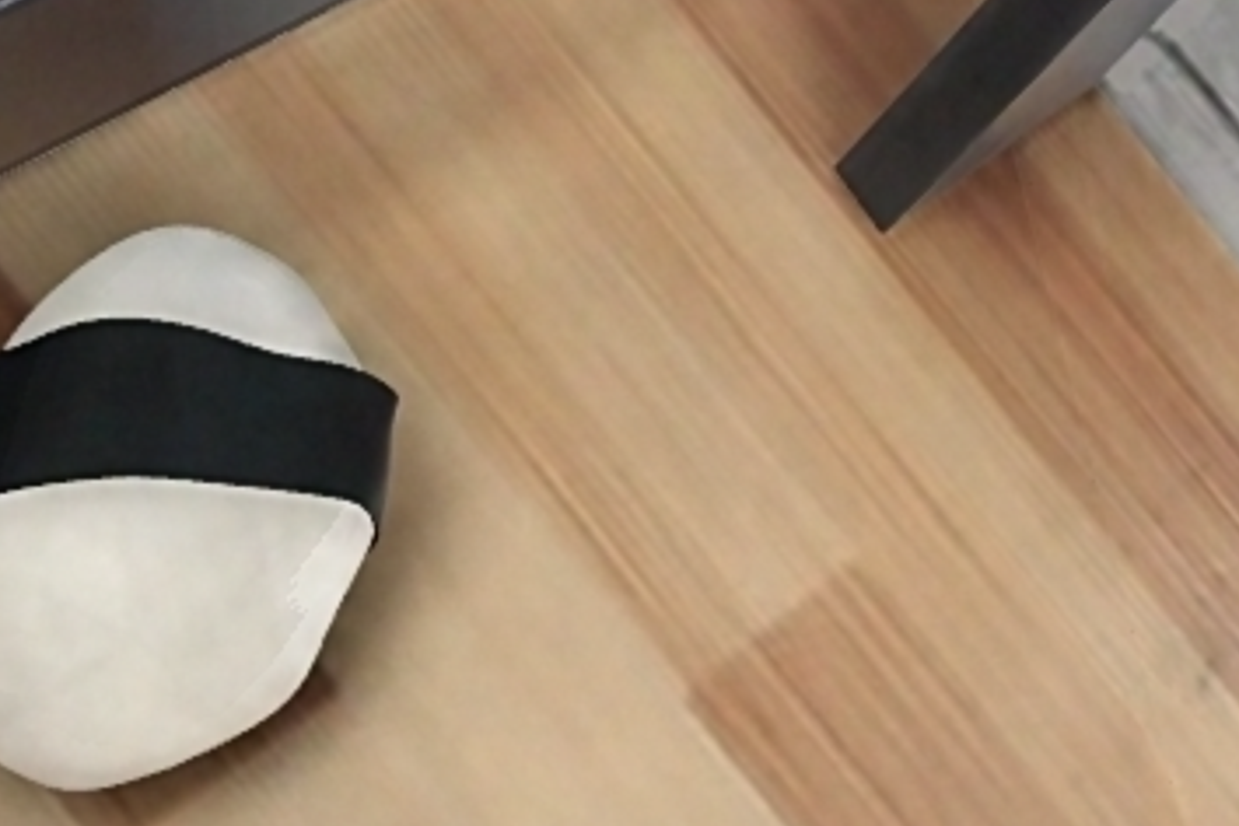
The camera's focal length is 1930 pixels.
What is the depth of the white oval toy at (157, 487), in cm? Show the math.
True size: about 5.4 cm
Edges: (8, 769), (278, 259)
Size in pixels = sqrt((278 - 8)^2 + (769 - 259)^2) = 577 px
Distance = focal length * true size / size in pixels = 1930 * 5.4 / 577 = 18.1 cm
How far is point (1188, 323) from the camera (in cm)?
26.2
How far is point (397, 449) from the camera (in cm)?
21.4
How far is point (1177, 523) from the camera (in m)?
0.251
